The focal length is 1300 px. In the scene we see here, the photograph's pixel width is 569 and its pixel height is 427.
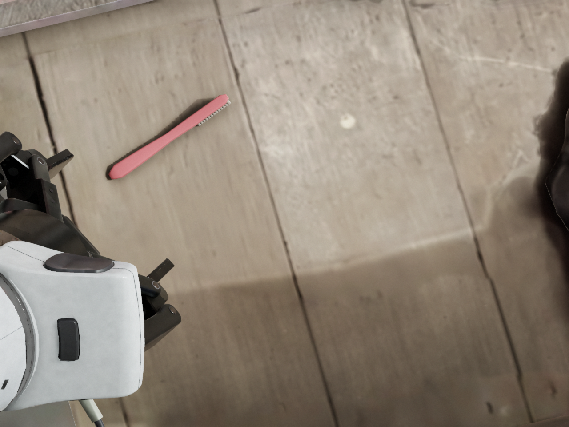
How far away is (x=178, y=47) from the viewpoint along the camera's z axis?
4.018 ft

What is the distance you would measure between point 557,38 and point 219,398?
0.48m

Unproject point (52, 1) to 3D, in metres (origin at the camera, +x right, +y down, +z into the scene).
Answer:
(-0.199, -0.182, 1.115)

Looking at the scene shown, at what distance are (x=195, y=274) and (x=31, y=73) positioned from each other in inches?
9.47

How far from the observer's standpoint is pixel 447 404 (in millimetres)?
1199

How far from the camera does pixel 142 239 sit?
1191 millimetres

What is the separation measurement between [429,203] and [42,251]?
2.134 feet

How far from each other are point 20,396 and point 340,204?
628mm

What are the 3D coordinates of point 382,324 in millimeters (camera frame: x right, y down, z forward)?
(90, 103, 1204)

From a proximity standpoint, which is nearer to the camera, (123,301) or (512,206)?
(123,301)

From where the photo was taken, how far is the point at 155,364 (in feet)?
3.85

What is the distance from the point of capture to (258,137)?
4.002 ft

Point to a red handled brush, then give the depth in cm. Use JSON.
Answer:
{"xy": [117, 171], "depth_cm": 119.0}

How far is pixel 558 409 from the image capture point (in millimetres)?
1211

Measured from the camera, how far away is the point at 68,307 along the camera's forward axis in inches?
24.08

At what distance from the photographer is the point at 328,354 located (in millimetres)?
1194

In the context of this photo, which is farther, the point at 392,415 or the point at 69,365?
the point at 392,415
